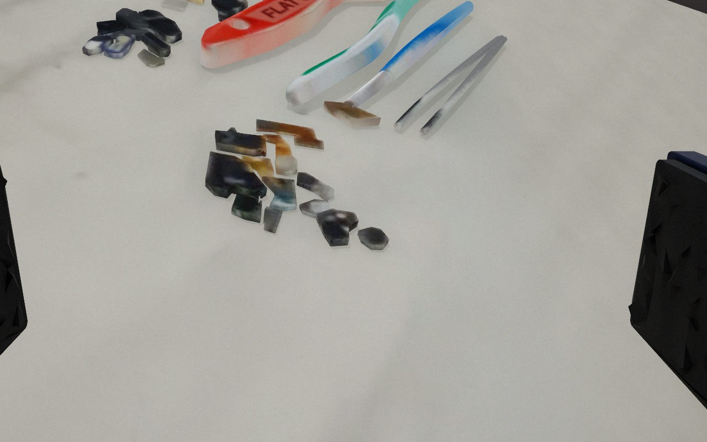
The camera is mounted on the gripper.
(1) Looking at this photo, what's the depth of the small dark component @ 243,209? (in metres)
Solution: 0.222 metres
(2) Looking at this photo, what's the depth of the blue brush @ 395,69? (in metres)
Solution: 0.303 metres
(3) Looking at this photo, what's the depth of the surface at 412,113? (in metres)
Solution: 0.286 metres
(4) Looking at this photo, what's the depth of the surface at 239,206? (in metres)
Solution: 0.222 metres
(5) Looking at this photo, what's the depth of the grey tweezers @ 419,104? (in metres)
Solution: 0.291 metres
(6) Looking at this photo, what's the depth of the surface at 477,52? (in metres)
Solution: 0.343 metres
